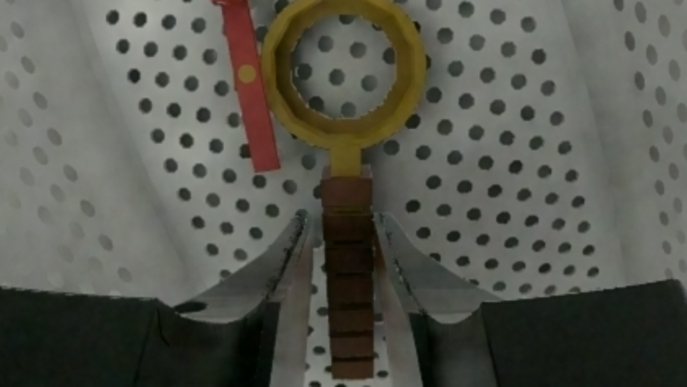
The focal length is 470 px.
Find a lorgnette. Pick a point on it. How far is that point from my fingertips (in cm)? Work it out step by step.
Where the fingertips would meet: pixel (347, 204), depth ≈ 14.4 cm
Lorgnette: pixel (351, 188), depth ≈ 13.6 cm
Ahead = object depth - fingertip depth = 13.6 - 14.4 = -0.8 cm
Right of the fingertips ≈ 0.1 cm
Down from the fingertips ≈ -0.6 cm
Straight-line distance = √(ahead² + right² + down²) = √((-0.8)² + 0.1² + (-0.6)²) = 1.0 cm
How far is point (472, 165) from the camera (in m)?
0.159
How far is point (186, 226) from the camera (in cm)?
16.3
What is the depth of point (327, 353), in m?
0.177
